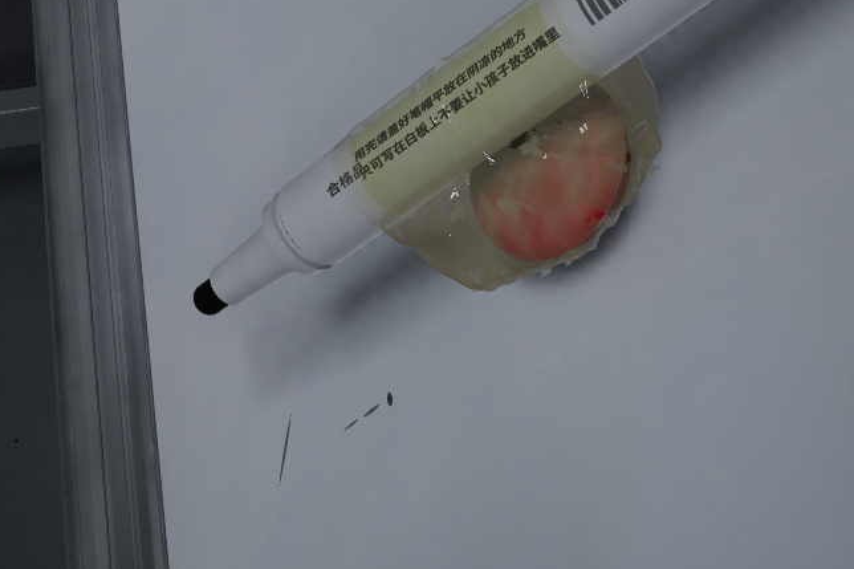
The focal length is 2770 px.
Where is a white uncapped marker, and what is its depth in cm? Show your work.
Pixel: (508, 116)
Edge pixels: (495, 19), (629, 204)
Size in pixels = √((629 − 495)² + (204 − 19)²) = 228 px
Actual size ≈ 3.4 cm
Distance from the camera = focal length × actual size ÷ size in pixels = 2770 × 3.4 ÷ 228 = 41.3 cm
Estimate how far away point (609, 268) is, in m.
0.418
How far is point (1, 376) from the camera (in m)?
1.496
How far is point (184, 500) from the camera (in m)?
0.473
